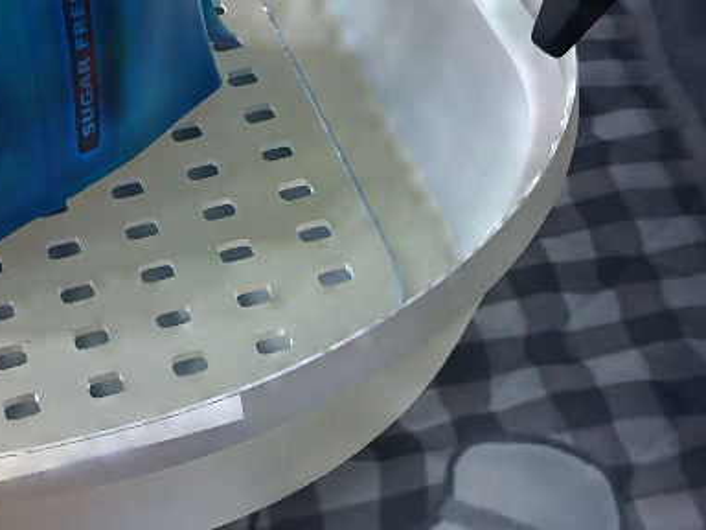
What's the distance to pixel column 434, row 464 from the camera position? In cm, please. Tell me briefly.

44.4 centimeters from the camera.

Give the depth of pixel column 357, row 28 relative to the camera. In cm, please. Tell me briefly.

About 54.7 centimeters from the camera.

From the camera's point of view, is pixel column 232, row 103 or pixel column 155, row 387 farther away? Answer in a sentence.

Pixel column 232, row 103 lies farther out.

